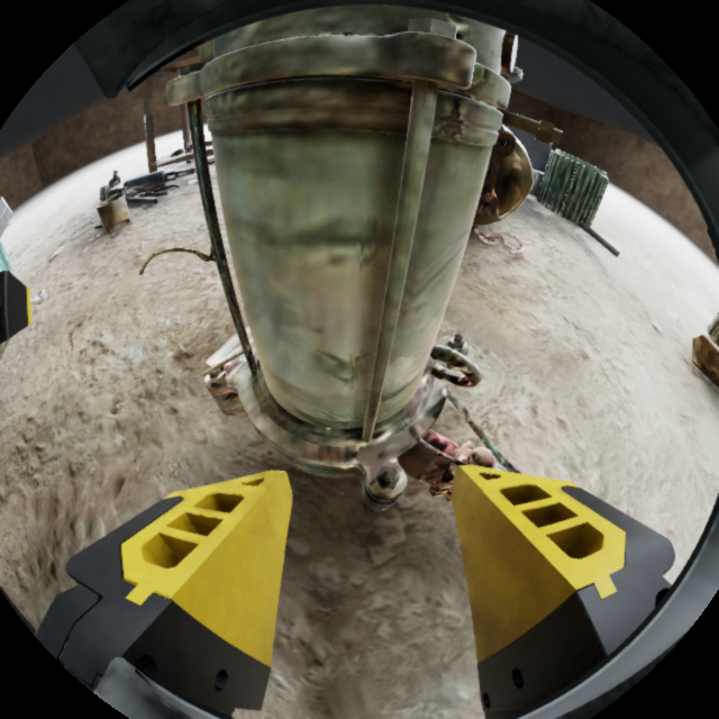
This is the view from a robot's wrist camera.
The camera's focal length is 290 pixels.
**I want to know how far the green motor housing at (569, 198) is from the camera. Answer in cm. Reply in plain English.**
Judging by eye, the green motor housing at (569, 198) is 69.6 cm from the camera.

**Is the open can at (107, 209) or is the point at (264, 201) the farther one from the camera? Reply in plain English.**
Out of the open can at (107, 209) and the point at (264, 201), the one further from the camera is the open can at (107, 209).

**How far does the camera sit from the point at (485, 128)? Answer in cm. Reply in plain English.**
The camera is separated from the point at (485, 128) by 6.2 cm.

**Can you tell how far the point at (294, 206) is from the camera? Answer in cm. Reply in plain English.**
In camera coordinates, the point at (294, 206) has a depth of 7.0 cm.

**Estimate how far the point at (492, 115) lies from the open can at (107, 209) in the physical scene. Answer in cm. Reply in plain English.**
The actual distance between the open can at (107, 209) and the point at (492, 115) is close to 85.5 cm.

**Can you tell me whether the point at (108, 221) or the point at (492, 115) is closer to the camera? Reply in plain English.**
Depth-wise, of the point at (108, 221) and the point at (492, 115), the nearer is the point at (492, 115).

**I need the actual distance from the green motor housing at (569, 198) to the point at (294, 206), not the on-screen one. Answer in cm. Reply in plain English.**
The 3D distance between the green motor housing at (569, 198) and the point at (294, 206) comes to 106.8 cm.

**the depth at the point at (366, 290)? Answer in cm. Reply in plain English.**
The distance from the camera to the point at (366, 290) is 9.2 cm.

